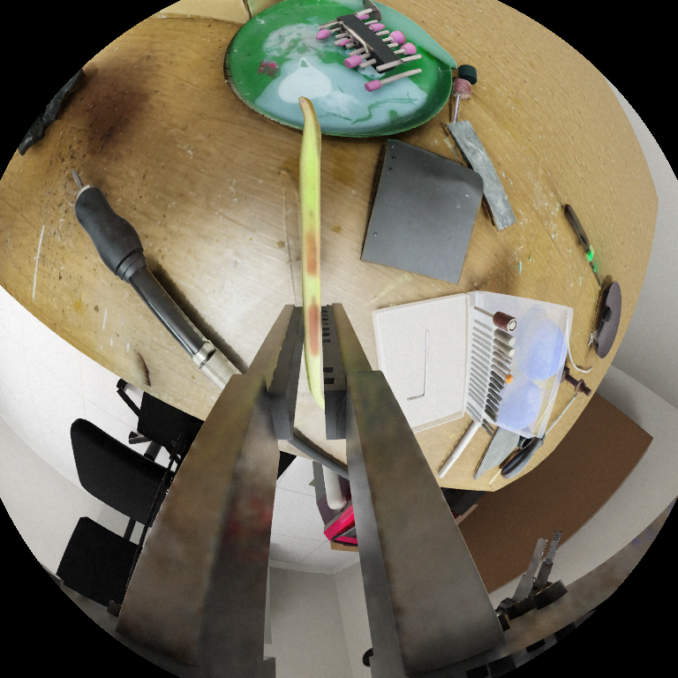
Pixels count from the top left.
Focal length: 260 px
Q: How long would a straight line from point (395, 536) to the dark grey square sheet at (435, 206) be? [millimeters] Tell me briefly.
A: Looks like 144 millimetres.
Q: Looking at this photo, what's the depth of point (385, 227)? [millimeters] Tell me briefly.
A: I'd estimate 125 millimetres.
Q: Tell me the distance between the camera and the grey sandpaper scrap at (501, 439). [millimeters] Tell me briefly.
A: Approximately 208 millimetres.
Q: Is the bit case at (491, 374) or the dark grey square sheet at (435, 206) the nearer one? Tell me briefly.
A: The dark grey square sheet is closer.
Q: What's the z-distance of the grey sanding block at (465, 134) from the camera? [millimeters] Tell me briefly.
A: 104 millimetres.
